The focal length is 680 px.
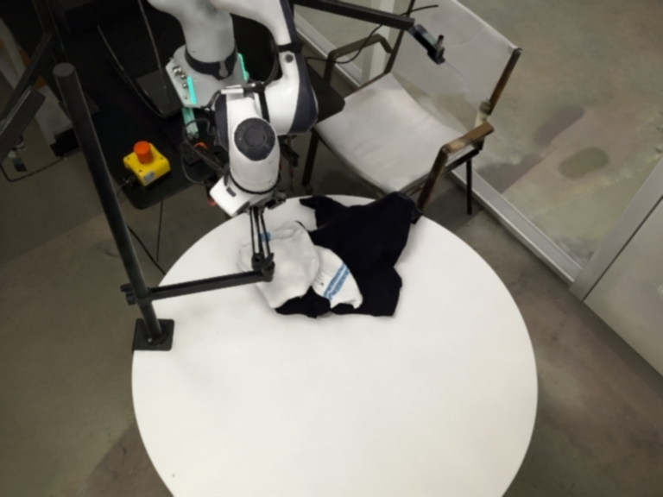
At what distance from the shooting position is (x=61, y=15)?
5.994 feet

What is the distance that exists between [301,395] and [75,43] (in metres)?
1.130

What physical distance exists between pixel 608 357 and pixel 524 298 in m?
0.343

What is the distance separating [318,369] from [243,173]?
21.23 inches

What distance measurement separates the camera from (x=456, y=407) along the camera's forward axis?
1.480 metres

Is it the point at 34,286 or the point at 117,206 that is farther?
the point at 34,286

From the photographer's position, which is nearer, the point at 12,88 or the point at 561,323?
the point at 561,323

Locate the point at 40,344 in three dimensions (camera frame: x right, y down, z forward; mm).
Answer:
(-959, 317, 2255)

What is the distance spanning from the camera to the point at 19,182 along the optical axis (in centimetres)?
260.9

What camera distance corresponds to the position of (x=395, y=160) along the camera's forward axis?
7.376 feet

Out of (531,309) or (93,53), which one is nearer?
(93,53)

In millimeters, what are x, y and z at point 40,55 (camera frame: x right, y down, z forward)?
(-622, -412, 1462)

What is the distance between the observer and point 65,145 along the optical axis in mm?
2653

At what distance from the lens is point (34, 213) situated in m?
2.536

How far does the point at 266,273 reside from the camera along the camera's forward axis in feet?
4.586

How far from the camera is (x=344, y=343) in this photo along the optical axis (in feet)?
5.077

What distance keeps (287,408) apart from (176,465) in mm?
252
